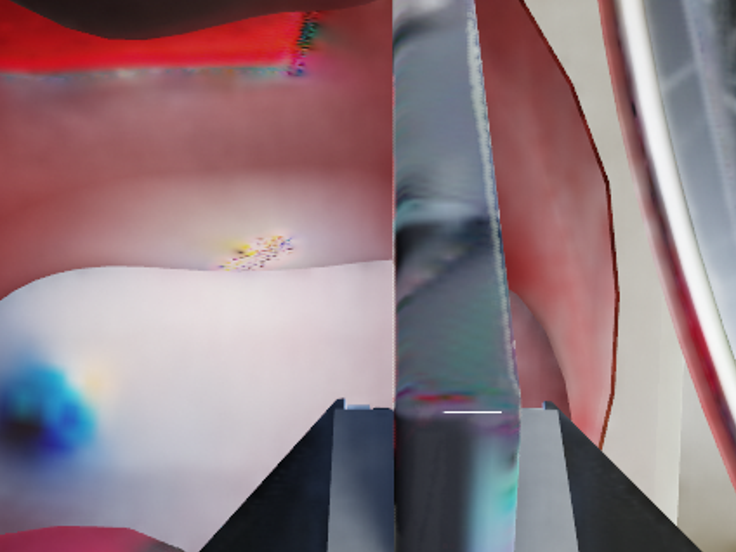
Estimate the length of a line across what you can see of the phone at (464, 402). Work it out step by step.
Actual size ≈ 1.1 cm
Opposite edges: (392, 402), (520, 402)
Size in pixels = 520 − 392 = 128 px
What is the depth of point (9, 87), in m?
0.528
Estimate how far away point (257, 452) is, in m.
0.665
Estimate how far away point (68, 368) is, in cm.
66.2
